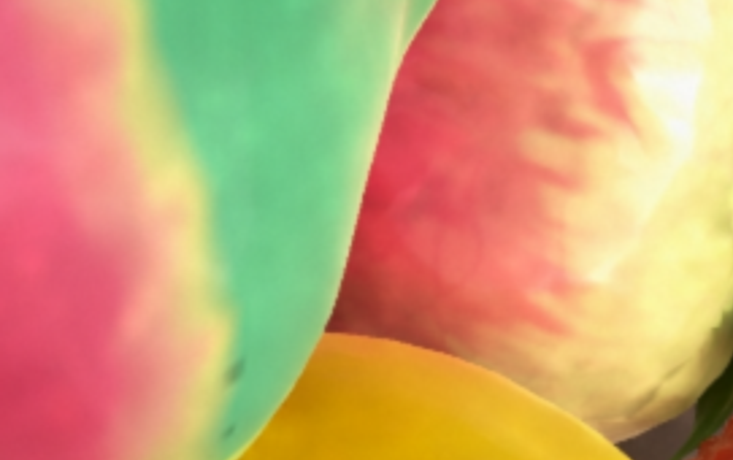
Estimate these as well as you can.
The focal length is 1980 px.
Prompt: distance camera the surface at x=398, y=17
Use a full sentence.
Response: From the lens, the surface at x=398, y=17 is about 7.5 centimeters away.

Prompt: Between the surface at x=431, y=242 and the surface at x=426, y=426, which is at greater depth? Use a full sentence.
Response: Between the surface at x=431, y=242 and the surface at x=426, y=426, the greater distance from the camera belongs to the surface at x=431, y=242.

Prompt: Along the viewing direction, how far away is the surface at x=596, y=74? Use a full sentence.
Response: The surface at x=596, y=74 appears at a camera distance of 12.2 centimeters.

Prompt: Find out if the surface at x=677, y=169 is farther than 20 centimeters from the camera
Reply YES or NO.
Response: NO

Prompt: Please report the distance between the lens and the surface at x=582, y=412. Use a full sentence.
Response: The surface at x=582, y=412 has a depth from the camera of 13.2 centimeters.

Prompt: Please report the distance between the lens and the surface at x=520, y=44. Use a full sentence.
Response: The camera is separated from the surface at x=520, y=44 by 12.1 centimeters.

